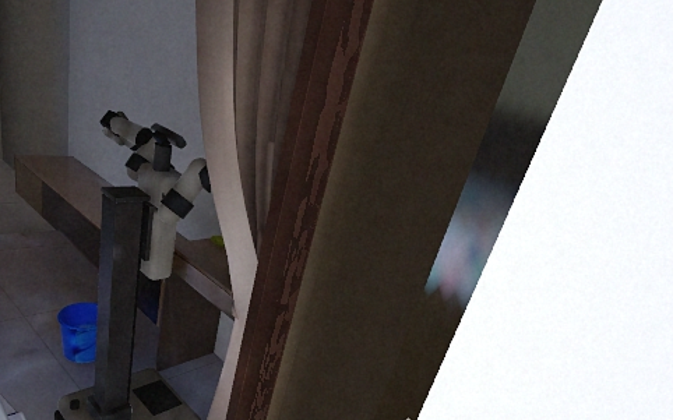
Q: If I'm looking through this camera, how far away is the spot at pixel [183, 201]?
A: 1.55 m
Q: Looking at this photo, would you say the spot at pixel [111, 286] is nearer to the camera than the spot at pixel [74, 317]?
A: Yes
Q: Depth to the spot at pixel [84, 352], please.
A: 2.34 m
Q: Measure the spot at pixel [111, 286] to the spot at pixel [84, 352], straight line.
A: 1.04 m
Q: Identify the one closer to the camera: the spot at pixel [157, 310] or the spot at pixel [57, 218].
A: The spot at pixel [157, 310]
Q: Distance of the spot at pixel [183, 201] relative to the spot at pixel [155, 391]?
A: 1.09 m
Q: What's the length of the vector from the spot at pixel [74, 317] to the spot at pixel [157, 310]?
A: 0.53 m
